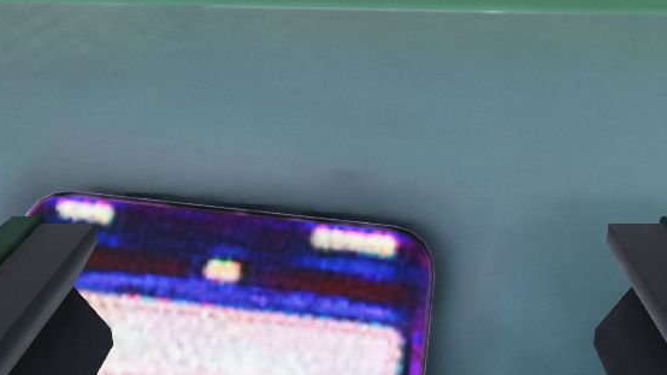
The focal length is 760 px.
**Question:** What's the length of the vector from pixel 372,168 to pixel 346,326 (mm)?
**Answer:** It's about 33 millimeters.

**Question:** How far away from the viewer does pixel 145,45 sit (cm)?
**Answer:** Roughly 16.0 centimeters.

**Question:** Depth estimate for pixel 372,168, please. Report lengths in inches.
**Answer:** The camera is 6.1 inches from pixel 372,168.

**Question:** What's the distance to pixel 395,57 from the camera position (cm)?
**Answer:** 15.6 centimeters or so.

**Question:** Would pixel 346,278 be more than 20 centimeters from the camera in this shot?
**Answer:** no

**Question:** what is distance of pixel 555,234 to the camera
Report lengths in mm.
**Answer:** Estimated at 151 millimeters.

